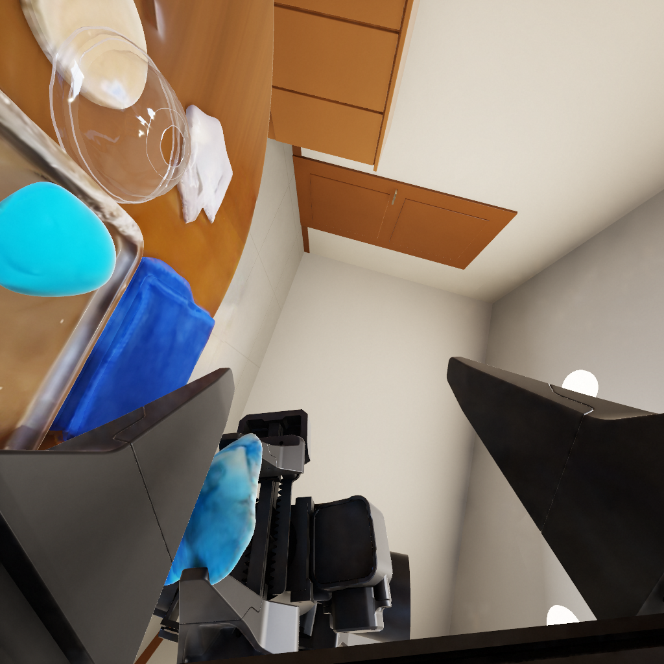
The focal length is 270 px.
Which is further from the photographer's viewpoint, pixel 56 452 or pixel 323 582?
pixel 323 582

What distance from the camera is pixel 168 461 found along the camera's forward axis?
0.07m

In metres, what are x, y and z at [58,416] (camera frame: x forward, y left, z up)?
(0.190, 0.190, -0.059)

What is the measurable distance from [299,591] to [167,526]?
15.8 cm

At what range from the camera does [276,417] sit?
9.56 inches

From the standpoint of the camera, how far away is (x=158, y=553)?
0.206 feet

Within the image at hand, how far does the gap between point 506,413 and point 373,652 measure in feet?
0.22

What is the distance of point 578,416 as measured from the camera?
0.199ft

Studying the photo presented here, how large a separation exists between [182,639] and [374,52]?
6.353ft

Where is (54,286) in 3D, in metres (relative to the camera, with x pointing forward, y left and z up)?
(0.134, 0.136, 0.022)

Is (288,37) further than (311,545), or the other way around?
(288,37)

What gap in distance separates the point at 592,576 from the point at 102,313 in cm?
26.2

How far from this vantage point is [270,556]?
0.19 meters

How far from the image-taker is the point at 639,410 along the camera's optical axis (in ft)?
0.20

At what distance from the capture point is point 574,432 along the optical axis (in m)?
0.06

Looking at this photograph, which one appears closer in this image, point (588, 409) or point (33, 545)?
point (33, 545)

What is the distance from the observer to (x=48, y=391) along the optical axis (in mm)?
174
